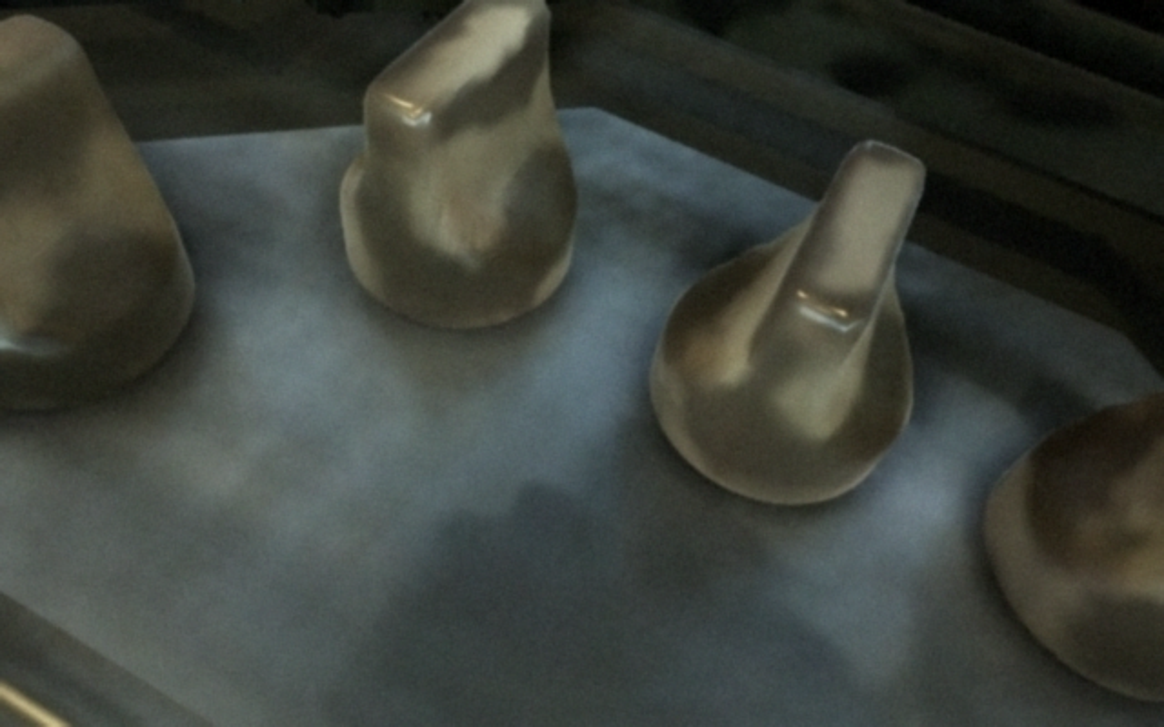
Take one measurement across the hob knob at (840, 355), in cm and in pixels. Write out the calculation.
Real size ≈ 4.0 cm
Edge pixels: (749, 247), (903, 430)
Size in the image = √((903 − 749)² + (430 − 247)²) = 239 px
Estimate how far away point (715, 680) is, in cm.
12.7
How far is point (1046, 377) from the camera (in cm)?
17.0
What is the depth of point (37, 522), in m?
0.128
